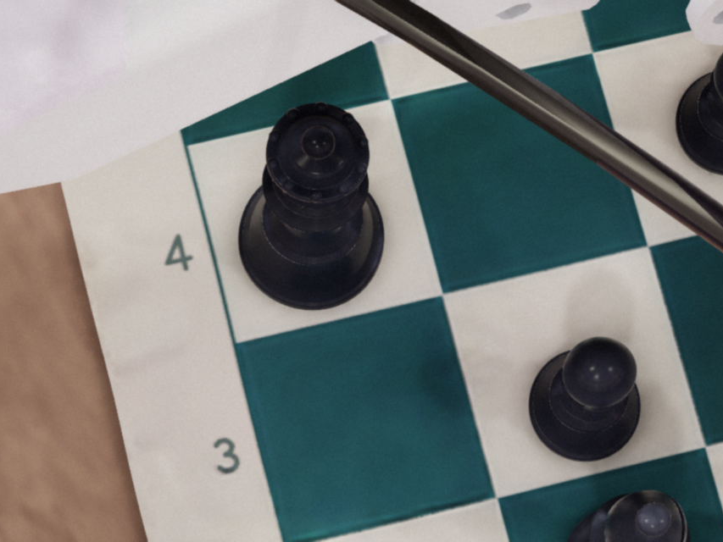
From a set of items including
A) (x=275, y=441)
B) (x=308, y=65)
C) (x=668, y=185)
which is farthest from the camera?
(x=275, y=441)

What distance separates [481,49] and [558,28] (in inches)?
9.86

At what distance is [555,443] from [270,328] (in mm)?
55

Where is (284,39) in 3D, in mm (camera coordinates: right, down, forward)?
(-8, -25, 331)

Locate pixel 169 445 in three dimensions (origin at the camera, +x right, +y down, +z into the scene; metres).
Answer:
(-0.034, 0.031, 0.539)

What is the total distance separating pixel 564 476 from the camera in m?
0.540

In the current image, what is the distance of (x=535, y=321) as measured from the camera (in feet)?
1.797

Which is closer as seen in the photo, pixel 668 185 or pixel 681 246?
pixel 668 185

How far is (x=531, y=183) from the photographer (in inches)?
21.86

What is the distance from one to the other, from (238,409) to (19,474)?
0.040m

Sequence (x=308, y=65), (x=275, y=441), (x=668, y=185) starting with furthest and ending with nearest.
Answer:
(x=275, y=441) → (x=308, y=65) → (x=668, y=185)

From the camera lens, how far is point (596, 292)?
0.550 metres

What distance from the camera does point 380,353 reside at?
0.545 m

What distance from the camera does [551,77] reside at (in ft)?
1.841

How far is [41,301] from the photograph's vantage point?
0.549 m

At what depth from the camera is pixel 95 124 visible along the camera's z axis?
1.045ft

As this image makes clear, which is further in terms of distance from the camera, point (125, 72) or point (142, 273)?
point (142, 273)

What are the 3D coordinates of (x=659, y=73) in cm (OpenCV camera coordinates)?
(5.5, -3.6, 56.2)

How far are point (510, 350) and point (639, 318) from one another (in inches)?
0.95

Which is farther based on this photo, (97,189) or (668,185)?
(97,189)

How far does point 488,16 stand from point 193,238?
0.206 metres

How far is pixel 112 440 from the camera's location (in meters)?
0.542
